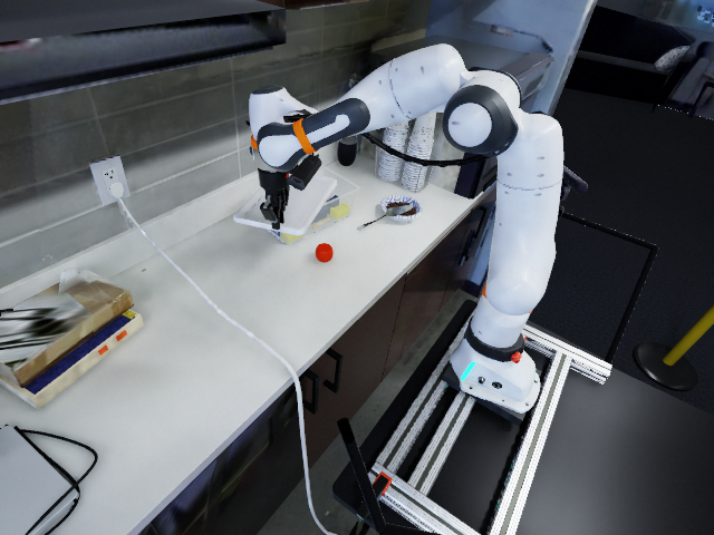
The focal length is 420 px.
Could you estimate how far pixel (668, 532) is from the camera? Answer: 86.6 centimetres
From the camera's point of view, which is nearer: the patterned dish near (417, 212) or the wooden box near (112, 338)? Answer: the wooden box
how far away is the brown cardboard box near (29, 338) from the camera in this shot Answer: 84.6 centimetres
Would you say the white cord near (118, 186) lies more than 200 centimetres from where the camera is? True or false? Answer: false
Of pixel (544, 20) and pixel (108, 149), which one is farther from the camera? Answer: pixel (544, 20)
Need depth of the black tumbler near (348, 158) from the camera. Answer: 171.6 centimetres
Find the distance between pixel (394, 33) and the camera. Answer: 176.7 centimetres
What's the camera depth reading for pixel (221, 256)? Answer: 124.6 centimetres
